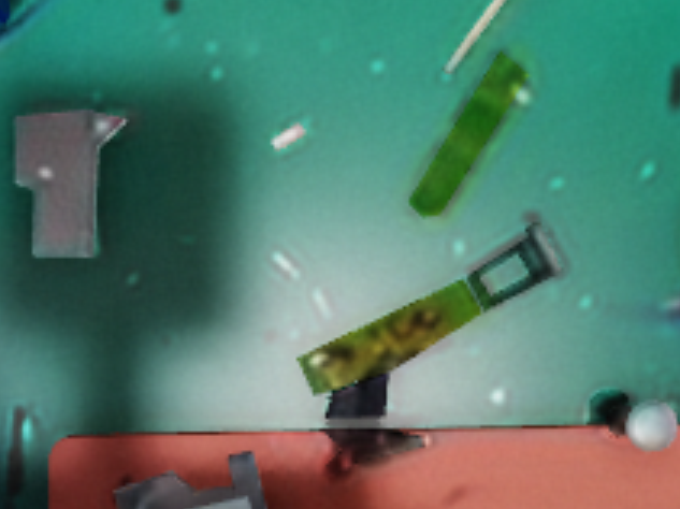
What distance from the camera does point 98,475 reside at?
0.148 meters

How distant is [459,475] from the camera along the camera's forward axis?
0.156 meters

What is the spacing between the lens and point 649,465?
0.528 ft

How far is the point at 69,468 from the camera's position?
5.82 inches

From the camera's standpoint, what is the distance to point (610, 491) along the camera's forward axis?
0.159 metres

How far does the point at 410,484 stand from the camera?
15.5 cm

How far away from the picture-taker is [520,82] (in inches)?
6.77
